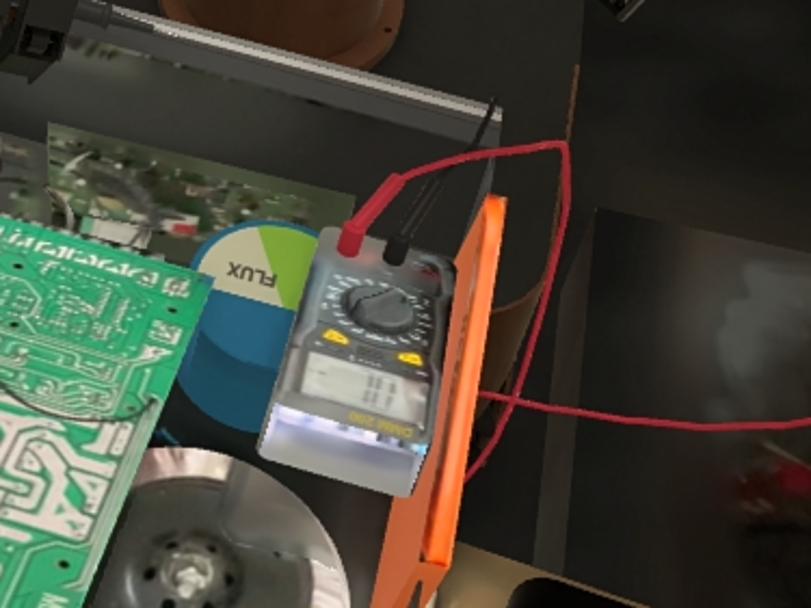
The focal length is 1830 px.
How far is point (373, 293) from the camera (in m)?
0.762
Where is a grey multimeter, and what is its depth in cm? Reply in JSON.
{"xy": [377, 435], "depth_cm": 68.9}
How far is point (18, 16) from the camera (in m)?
0.757
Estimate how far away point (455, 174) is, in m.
0.843
